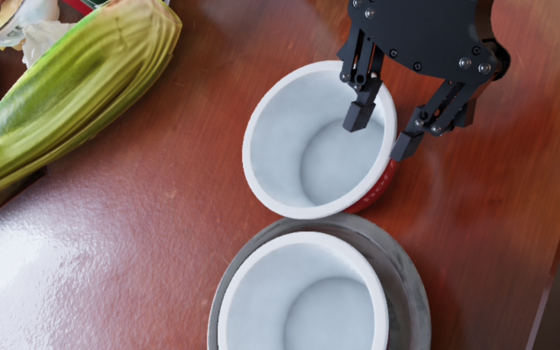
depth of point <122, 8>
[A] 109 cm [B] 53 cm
[B]
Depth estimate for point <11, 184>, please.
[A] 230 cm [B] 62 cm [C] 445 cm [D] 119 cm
[B]
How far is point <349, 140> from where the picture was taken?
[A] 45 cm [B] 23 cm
[A]
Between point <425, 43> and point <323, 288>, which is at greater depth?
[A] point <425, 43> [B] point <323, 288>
[B]
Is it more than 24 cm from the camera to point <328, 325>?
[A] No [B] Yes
[B]
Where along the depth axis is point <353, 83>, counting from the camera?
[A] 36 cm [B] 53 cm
[A]
